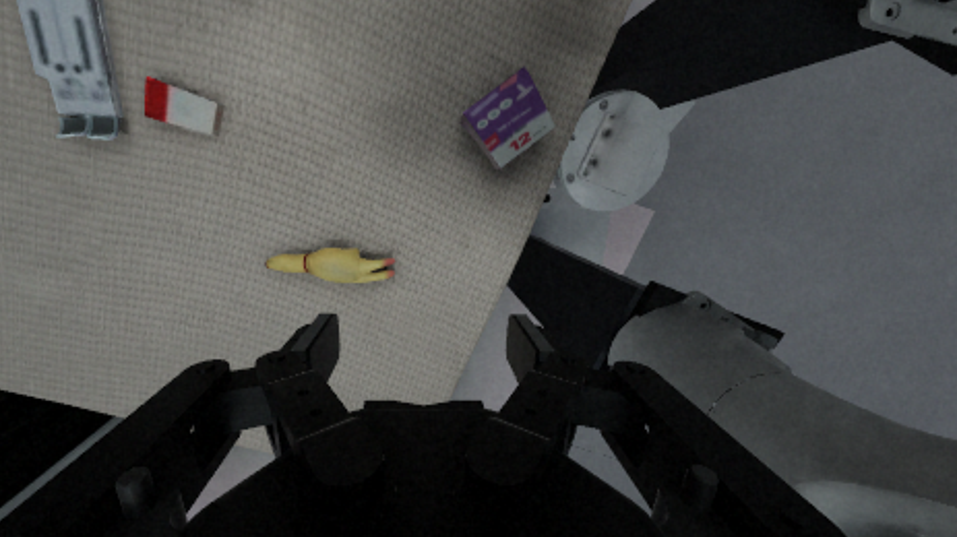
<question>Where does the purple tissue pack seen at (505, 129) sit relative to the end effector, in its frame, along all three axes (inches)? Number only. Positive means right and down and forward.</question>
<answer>(+3.2, -4.5, +9.0)</answer>
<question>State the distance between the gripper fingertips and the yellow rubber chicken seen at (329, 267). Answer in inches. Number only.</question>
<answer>9.9</answer>
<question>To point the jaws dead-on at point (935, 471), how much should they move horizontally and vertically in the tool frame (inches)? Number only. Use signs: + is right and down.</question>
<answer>(+11.7, +3.8)</answer>
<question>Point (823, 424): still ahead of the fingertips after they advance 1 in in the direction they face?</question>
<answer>yes</answer>
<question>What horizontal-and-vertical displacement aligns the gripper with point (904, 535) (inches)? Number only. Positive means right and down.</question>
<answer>(+12.4, +6.2)</answer>
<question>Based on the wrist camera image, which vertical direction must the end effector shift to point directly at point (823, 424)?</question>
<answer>down</answer>
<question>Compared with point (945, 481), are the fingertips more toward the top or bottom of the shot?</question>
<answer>top</answer>
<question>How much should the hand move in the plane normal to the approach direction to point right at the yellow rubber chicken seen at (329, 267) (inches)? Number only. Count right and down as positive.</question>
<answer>(-4.1, +1.0)</answer>
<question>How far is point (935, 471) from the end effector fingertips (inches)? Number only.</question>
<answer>12.3</answer>
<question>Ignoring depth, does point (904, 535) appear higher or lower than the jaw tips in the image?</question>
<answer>lower</answer>
